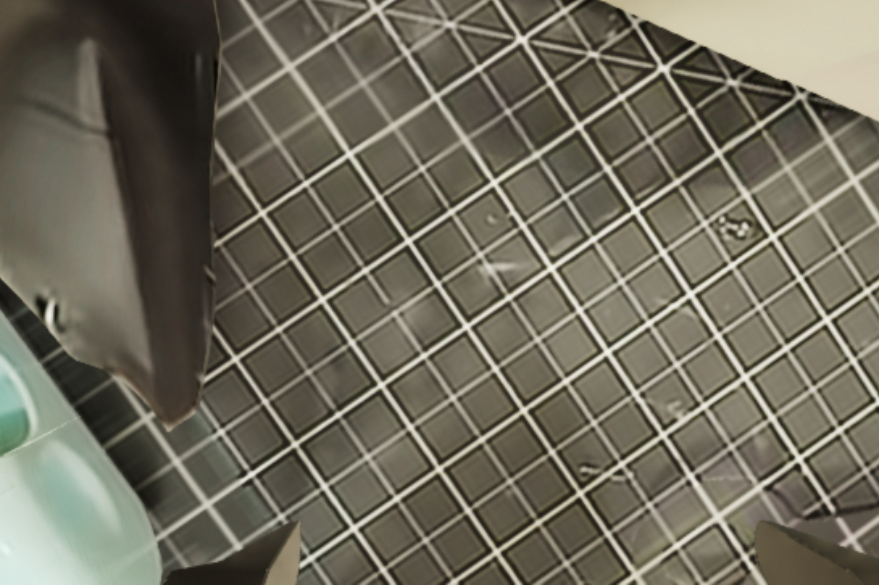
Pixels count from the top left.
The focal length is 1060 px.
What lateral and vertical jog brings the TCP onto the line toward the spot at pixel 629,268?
3.5 centimetres right, then 2.8 centimetres up

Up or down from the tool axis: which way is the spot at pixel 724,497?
down

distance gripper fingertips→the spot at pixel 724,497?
11.5 centimetres

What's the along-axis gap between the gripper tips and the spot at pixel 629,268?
9.6 centimetres

